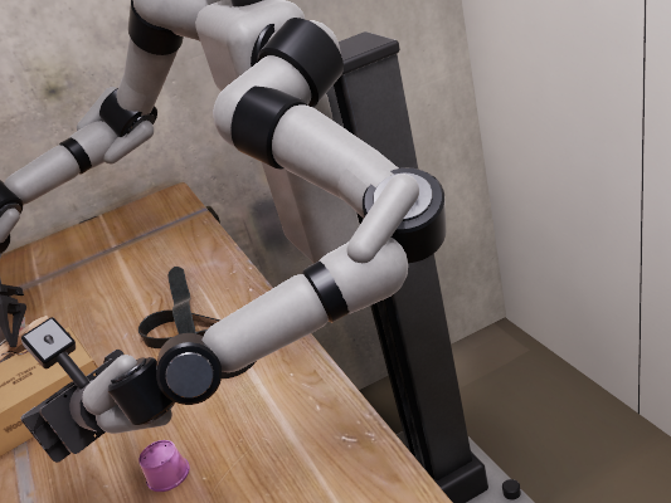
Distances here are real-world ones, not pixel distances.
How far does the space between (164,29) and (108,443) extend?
638 millimetres

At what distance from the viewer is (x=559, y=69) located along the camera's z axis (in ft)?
5.54

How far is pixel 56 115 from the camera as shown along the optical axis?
1.64 m

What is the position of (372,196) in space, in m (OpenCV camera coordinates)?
(0.039, -0.056, 0.772)

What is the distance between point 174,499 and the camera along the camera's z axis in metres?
0.89

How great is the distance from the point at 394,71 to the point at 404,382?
608mm

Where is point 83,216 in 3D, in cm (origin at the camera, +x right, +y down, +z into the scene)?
(-60.6, -7.7, 174.0)

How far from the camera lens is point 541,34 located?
5.571ft

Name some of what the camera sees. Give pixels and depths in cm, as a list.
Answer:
- black belt [176, 282]: 135.3 cm

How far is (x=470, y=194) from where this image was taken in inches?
85.55

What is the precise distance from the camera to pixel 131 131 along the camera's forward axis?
1334 mm

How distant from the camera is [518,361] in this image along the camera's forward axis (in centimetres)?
222.6

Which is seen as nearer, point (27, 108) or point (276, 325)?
point (276, 325)

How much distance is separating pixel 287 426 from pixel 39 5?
110.7cm

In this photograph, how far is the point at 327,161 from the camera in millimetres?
816

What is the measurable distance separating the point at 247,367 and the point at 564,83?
1.06 metres
